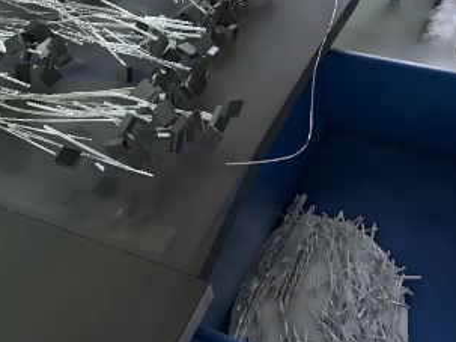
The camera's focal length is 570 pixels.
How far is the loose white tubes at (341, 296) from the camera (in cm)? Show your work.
Real size ~ 23.8 cm
Opposite edges: (256, 259), (407, 325)
Apparent size = sqrt((407 - 256)**2 + (325 - 259)**2) = 165 px
Distance = focal length * real size / apparent size = 570 * 23.8 / 165 = 82.2 cm
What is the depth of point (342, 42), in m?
2.153
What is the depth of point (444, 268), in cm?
85.1
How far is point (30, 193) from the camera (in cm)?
73.9
